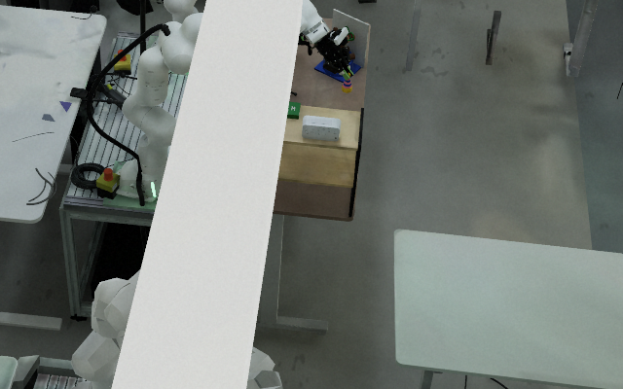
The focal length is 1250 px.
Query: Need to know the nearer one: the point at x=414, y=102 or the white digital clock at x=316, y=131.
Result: The white digital clock at x=316, y=131
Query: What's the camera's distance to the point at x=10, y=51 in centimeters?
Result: 524 centimetres
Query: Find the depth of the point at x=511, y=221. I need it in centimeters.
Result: 584 centimetres
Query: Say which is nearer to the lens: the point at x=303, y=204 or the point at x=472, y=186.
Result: The point at x=303, y=204
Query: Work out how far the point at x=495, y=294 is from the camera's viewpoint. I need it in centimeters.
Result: 438 centimetres
